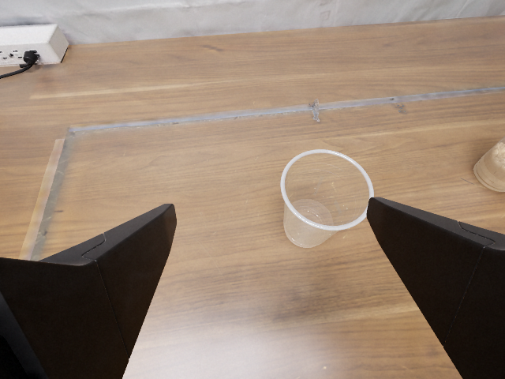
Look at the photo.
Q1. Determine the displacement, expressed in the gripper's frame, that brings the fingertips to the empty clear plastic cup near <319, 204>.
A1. right: 0.094 m; down: 0.109 m; forward: 0.219 m

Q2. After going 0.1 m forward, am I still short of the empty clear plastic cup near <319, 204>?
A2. yes

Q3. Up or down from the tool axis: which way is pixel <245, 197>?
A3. down

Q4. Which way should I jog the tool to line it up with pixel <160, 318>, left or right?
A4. left

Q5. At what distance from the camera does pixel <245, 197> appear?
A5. 0.392 m

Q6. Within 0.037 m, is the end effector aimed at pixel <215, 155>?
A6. no

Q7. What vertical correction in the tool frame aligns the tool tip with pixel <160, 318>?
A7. down: 0.214 m

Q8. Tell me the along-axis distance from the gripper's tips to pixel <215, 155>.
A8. 0.318 m

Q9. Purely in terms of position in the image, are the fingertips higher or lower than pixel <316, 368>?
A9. higher

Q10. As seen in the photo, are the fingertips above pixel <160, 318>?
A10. yes

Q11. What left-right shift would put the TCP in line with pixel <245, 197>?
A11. left: 0.014 m

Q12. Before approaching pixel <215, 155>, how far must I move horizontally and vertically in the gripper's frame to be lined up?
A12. left: 0.063 m; down: 0.064 m

